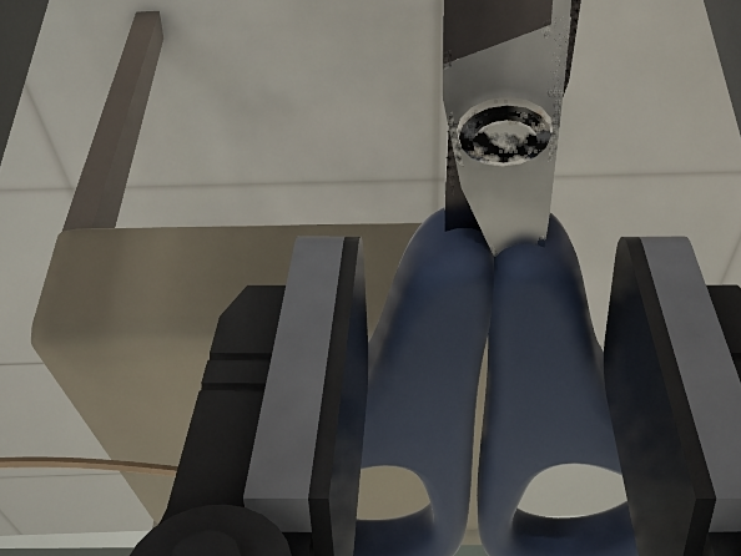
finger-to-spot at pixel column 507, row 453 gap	0.033 metres
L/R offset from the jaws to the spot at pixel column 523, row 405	0.005 metres right
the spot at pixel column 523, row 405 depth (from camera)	0.126 metres
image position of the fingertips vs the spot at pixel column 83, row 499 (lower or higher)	higher
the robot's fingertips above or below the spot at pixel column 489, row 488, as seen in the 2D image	above
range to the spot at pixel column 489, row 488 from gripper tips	0.047 metres
